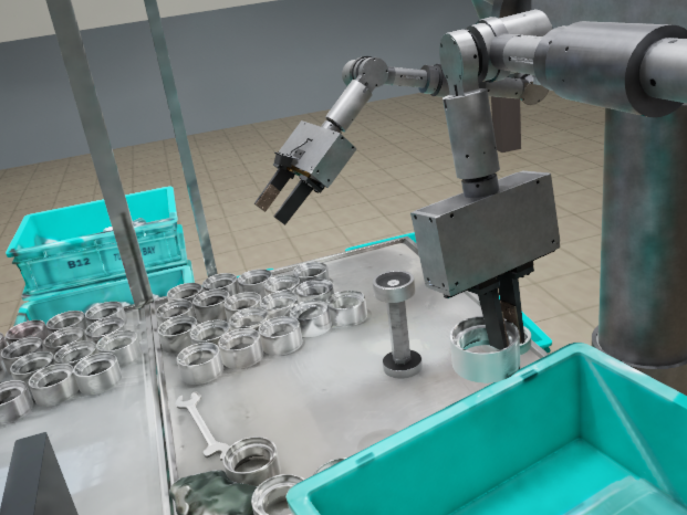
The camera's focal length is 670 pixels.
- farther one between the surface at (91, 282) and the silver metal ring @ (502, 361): The surface at (91, 282).
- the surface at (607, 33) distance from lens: 46.4 centimeters.
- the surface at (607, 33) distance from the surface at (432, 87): 79.2 centimeters.
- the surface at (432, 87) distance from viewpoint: 123.9 centimeters.
